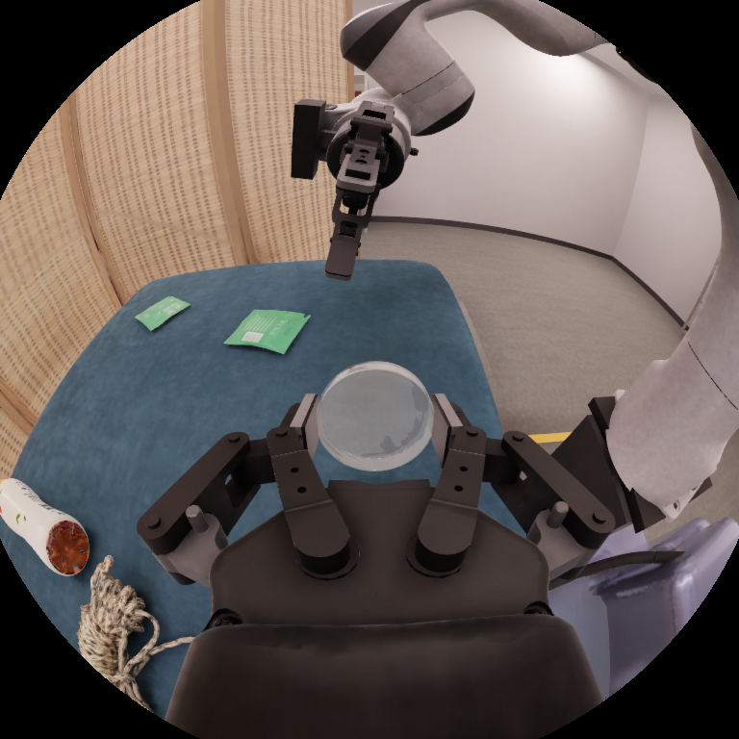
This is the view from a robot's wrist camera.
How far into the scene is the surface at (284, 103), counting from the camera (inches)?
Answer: 19.0 inches
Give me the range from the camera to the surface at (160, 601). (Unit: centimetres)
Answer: 12.5 centimetres
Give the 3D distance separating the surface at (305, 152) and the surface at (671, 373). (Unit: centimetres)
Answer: 42.0 centimetres
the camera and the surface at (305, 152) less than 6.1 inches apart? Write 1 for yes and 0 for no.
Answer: 0
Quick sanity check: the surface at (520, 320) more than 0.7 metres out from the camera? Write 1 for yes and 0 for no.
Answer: 1
